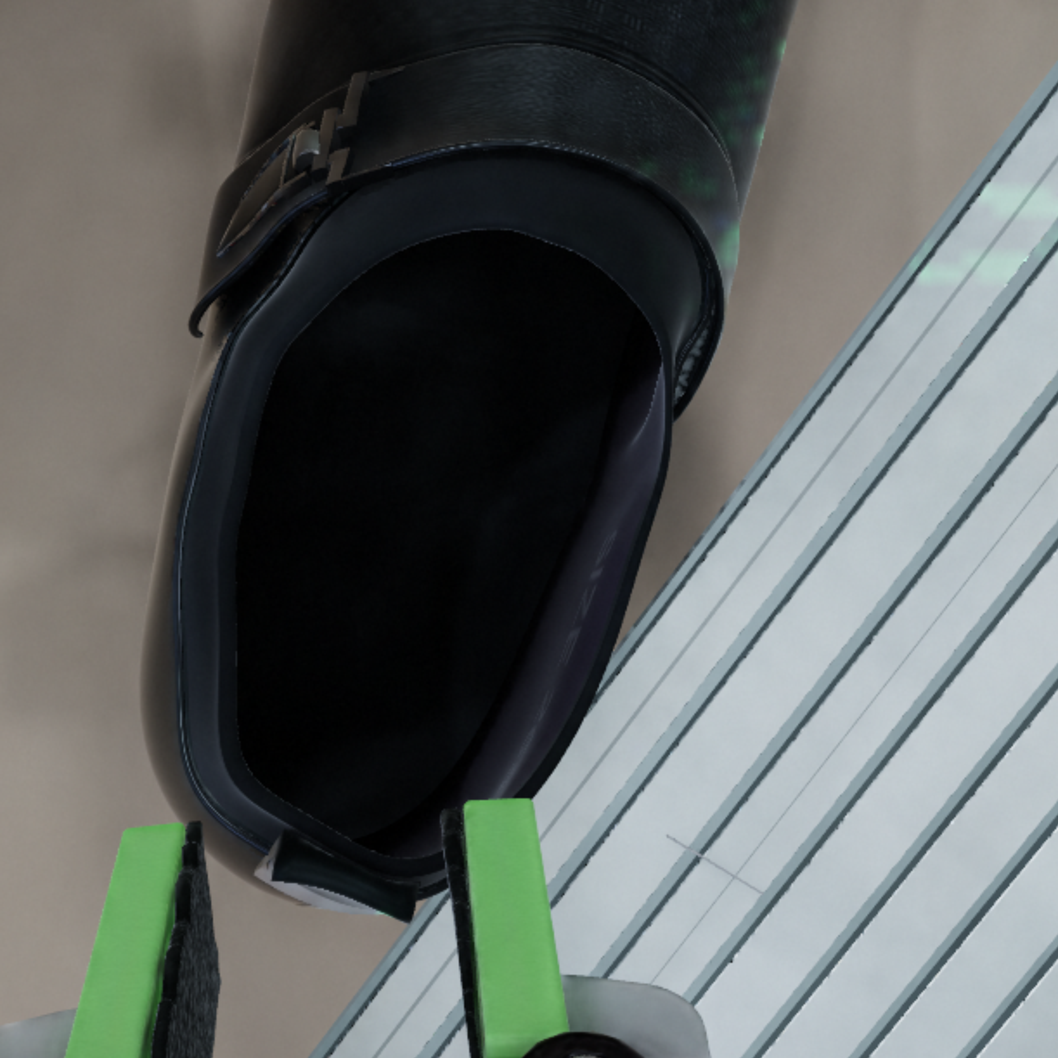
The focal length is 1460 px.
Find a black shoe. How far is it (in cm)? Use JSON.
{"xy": [548, 293], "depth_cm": 27.6}
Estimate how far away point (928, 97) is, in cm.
30.1
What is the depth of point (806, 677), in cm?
46.3
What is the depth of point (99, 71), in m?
0.293
